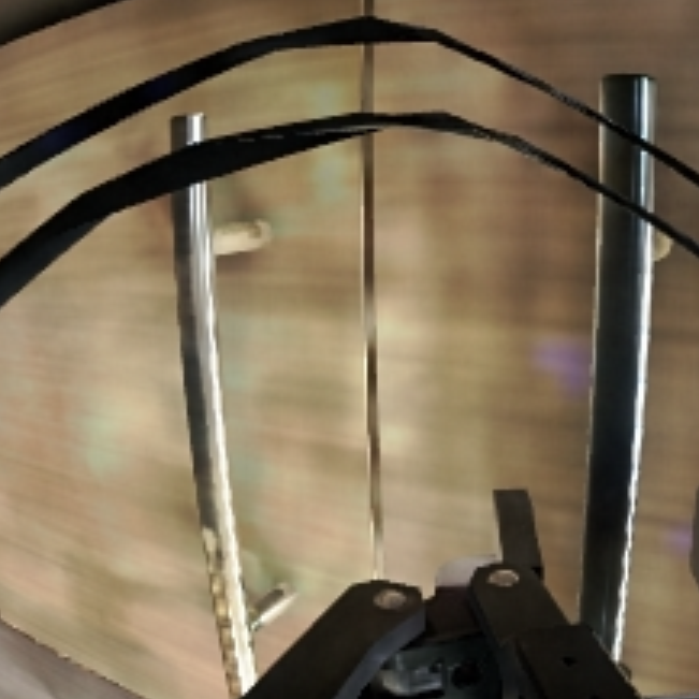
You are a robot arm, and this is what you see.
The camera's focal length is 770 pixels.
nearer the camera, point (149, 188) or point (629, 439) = point (149, 188)
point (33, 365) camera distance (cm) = 33.7
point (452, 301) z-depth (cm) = 21.4
